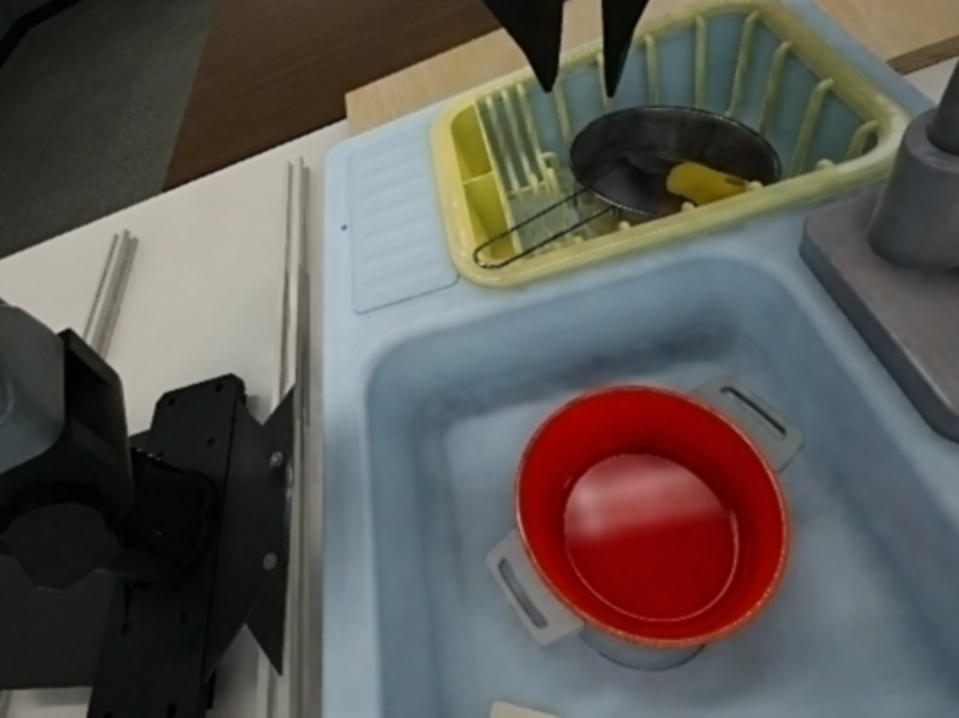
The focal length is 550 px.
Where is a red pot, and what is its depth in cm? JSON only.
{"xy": [630, 529], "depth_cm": 22.9}
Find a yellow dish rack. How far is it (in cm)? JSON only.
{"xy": [476, 190], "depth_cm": 29.3}
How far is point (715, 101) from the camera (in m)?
0.333
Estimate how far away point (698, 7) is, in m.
0.293
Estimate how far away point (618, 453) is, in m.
0.248
